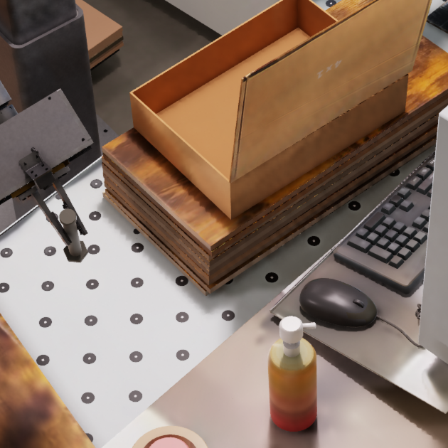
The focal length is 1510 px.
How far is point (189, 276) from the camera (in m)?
2.361
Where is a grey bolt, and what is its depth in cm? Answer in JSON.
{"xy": [69, 215], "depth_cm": 191.6}
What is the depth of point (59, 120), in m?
1.943
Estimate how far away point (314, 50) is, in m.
2.074
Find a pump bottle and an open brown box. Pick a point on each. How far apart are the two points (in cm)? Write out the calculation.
Pump bottle: at (288, 415), depth ≈ 200.6 cm
Open brown box: at (241, 150), depth ≈ 215.9 cm
Gap across the image ≈ 35.9 cm
Depth gap = 215.9 - 200.6 = 15.3 cm
Straight-line distance = sqrt(gap across the image^2 + depth gap^2) = sqrt(35.9^2 + 15.3^2) = 39.0 cm
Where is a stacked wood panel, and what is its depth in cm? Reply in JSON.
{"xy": [149, 208], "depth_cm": 236.4}
